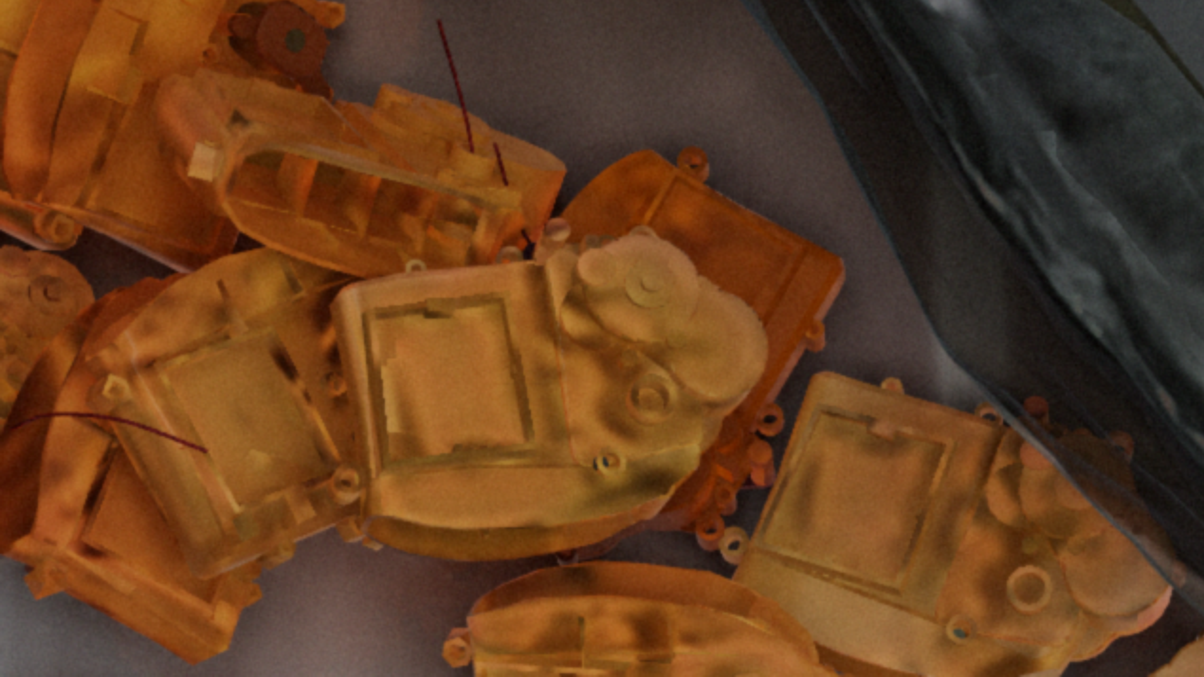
Query: I'd like to know the width of the orange gearbox at (471, 408).
[a] 0.097 meters
[b] 0.025 meters
[c] 0.049 meters
[d] 0.193 meters
Result: [a]
Query: distance camera the orange gearbox at (471, 408)
[a] 2.528 meters
[b] 1.477 meters
[c] 0.863 meters
Result: [c]
